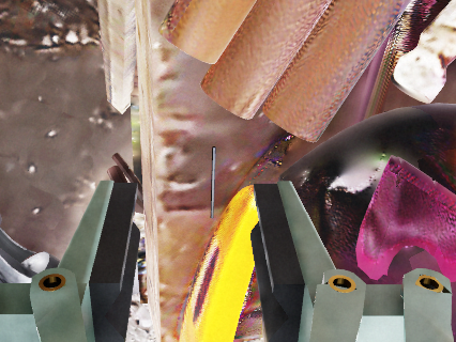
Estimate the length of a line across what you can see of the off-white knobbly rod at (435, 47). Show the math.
Real span ≈ 1.7 cm
Edges: (420, 36), (453, 60)
Apparent span = sqrt((453 - 420)^2 + (60 - 36)^2) = 41 px
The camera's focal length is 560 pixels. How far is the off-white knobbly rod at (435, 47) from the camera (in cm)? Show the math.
Distance = focal length * real span / apparent span = 560 * 1.7 / 41 = 23.2 cm
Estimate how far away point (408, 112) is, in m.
0.222
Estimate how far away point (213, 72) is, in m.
0.205
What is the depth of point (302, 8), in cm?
19.1
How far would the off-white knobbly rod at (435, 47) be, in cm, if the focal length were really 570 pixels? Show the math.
Distance = focal length * real span / apparent span = 570 * 1.7 / 41 = 23.6 cm
